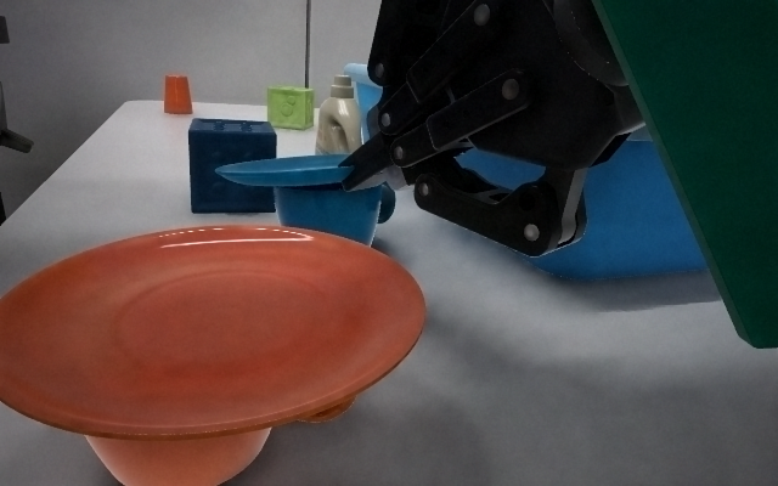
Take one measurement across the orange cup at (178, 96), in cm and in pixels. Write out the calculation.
Physical span ≈ 5.5 cm
Endpoints: (178, 75), (178, 113)
Apparent span = 113 − 75 = 38 px
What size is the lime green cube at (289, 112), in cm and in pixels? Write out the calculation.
Physical span ≈ 6.1 cm
Endpoints: (288, 128), (292, 86)
Apparent span = √((292 − 288)² + (128 − 86)²) = 42 px
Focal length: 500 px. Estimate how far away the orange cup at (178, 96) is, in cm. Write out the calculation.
Depth = focal length × physical span ÷ apparent span = 500 × 5.5 ÷ 38 = 72.4 cm
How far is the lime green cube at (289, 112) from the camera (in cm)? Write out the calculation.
Depth = focal length × physical span ÷ apparent span = 500 × 6.1 ÷ 42 = 72.6 cm
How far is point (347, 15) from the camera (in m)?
0.945
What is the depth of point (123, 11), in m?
0.823
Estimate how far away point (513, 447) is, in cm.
15.2
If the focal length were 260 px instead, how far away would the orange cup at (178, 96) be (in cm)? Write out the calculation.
Depth = focal length × physical span ÷ apparent span = 260 × 5.5 ÷ 38 = 37.6 cm
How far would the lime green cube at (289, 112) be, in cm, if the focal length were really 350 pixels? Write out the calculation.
Depth = focal length × physical span ÷ apparent span = 350 × 6.1 ÷ 42 = 50.8 cm
